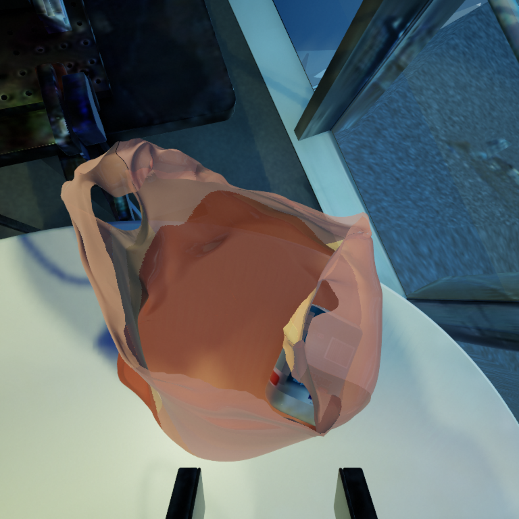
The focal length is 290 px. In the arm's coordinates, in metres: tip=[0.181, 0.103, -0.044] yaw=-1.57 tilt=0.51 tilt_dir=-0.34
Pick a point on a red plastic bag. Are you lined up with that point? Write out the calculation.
Red plastic bag: at (199, 263)
Spot straight below the gripper: (247, 418)
Offset right in the picture ≈ -0.028 m
Offset up in the picture ≈ 0.091 m
Picture right, in the arm's axes = (cos(yaw), sin(yaw)) = (cos(-1.57), sin(-1.57)) = (0.001, -1.000)
Picture up, in the arm's axes = (-sin(yaw), cos(yaw)) = (1.000, 0.001)
Move = offset right × picture right + offset up × picture up = -0.028 × (0.001, -1.000) + 0.091 × (1.000, 0.001) = (0.091, 0.028) m
New position = tip + move = (0.181, 0.103) + (0.091, 0.028) = (0.272, 0.131) m
Length of the move = √(0.091² + 0.028²) = 0.095 m
Lined up (within 0.02 m)? 0.095 ≥ 0.02, so no
